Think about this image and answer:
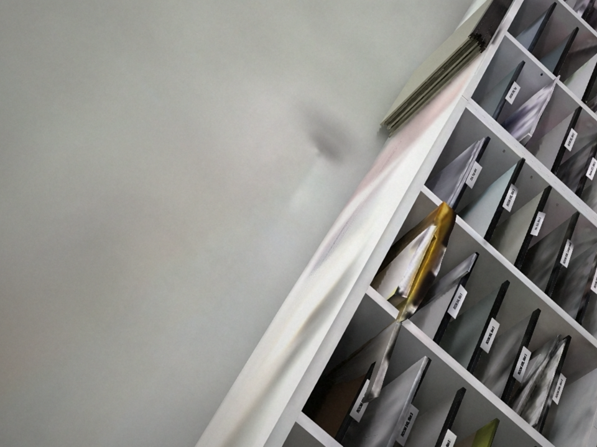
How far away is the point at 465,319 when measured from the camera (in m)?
1.797

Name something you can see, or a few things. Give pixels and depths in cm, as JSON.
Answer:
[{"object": "letters", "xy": [526, 113], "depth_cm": 208.4}]

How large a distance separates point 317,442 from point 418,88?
963 mm

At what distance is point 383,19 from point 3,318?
1201mm

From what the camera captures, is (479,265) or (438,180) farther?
(438,180)

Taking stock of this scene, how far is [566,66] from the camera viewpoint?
7.788 feet

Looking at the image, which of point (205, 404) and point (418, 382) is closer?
point (418, 382)

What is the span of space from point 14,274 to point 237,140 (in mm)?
533

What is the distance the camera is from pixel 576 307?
183.6 centimetres

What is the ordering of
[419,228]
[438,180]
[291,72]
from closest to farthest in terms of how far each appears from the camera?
[419,228]
[438,180]
[291,72]

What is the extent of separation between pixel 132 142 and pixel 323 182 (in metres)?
0.374

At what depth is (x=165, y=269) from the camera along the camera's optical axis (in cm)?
179.7

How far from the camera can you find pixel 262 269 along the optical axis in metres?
1.911

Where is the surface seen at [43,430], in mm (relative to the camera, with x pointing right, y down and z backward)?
(-325, 264, -1537)

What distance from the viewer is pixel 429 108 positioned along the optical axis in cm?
211.4

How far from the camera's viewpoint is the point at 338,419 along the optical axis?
4.793 feet

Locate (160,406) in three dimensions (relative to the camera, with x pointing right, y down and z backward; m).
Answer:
(-0.190, 0.253, -1.659)

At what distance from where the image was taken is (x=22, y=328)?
1.600m
